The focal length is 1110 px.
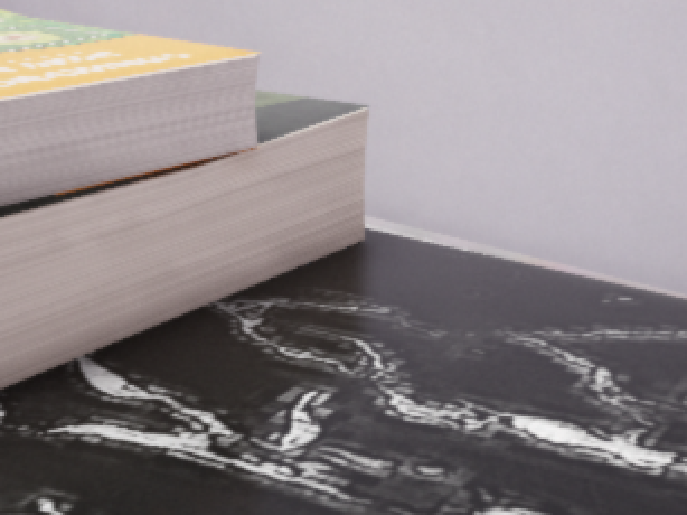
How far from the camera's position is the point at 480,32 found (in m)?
0.37

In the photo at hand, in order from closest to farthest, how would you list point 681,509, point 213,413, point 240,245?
point 681,509
point 213,413
point 240,245

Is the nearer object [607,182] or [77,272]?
[77,272]

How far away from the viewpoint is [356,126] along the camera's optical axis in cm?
29.6

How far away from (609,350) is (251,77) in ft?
0.33

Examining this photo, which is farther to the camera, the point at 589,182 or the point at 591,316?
the point at 589,182

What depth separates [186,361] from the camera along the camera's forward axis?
0.23 metres

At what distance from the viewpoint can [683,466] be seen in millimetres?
201

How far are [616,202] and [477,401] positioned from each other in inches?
6.14

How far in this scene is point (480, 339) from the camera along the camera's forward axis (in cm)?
24.9

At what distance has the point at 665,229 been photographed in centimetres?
35.1

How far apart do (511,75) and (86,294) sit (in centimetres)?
18.5

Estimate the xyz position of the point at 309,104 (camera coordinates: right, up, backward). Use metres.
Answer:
(-0.009, 0.042, -0.302)

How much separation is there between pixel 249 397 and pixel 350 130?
98 millimetres

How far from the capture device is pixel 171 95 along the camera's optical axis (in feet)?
0.78

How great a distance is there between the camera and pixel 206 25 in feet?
1.40

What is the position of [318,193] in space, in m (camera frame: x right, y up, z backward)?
(-0.006, 0.017, -0.288)
